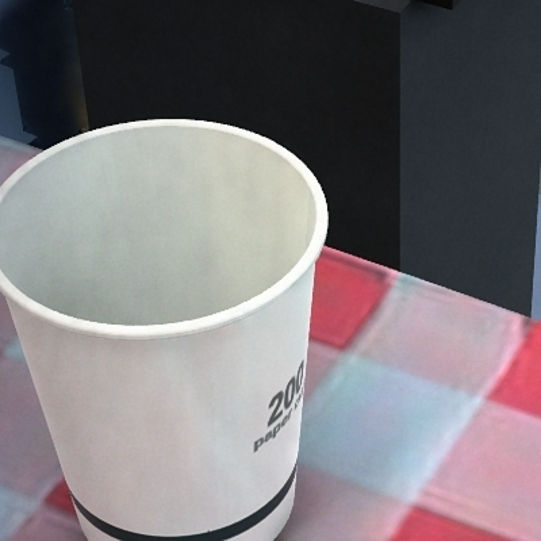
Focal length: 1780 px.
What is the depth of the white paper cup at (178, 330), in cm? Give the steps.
True size ≈ 6.1 cm
Edge pixels: (16, 330), (309, 330)
Size in the image = 309 − 16 = 293 px
Depth = focal length × true size ÷ size in the image = 1780 × 6.1 ÷ 293 = 37.1 cm
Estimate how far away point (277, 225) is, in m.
0.406
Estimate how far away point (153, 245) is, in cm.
42.1
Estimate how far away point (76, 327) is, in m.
0.351
